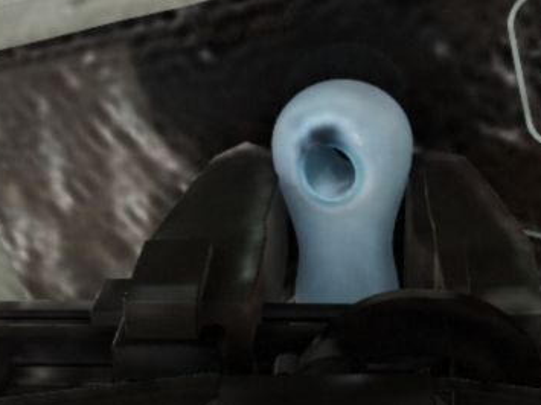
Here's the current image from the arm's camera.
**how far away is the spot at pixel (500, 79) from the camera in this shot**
16.6 cm

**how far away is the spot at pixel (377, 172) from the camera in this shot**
15.5 cm

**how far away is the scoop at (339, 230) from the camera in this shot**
15.9 cm

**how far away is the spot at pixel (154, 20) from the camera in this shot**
16.8 cm

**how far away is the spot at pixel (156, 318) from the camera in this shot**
12.7 cm

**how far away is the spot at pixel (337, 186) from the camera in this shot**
16.2 cm

